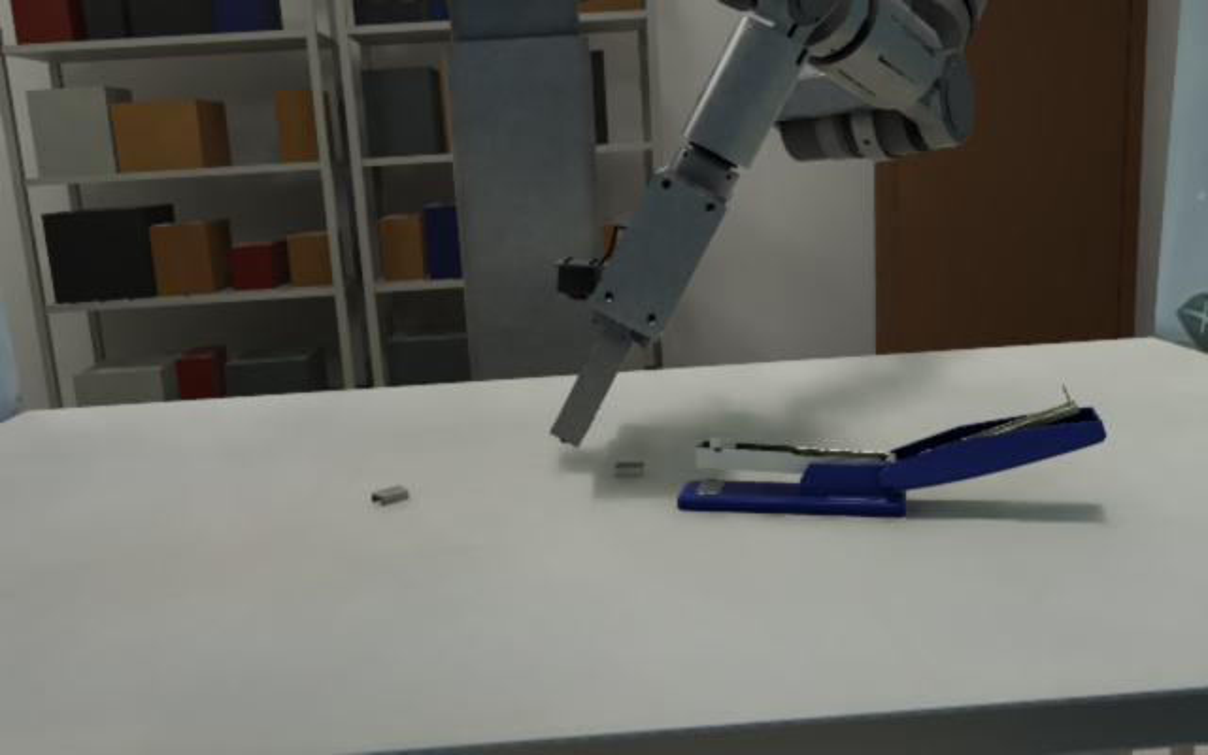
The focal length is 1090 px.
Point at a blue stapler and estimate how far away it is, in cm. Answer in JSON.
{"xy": [820, 491], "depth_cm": 58.8}
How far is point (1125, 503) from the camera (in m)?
0.575
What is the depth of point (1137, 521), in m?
0.547
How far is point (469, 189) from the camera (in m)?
1.142
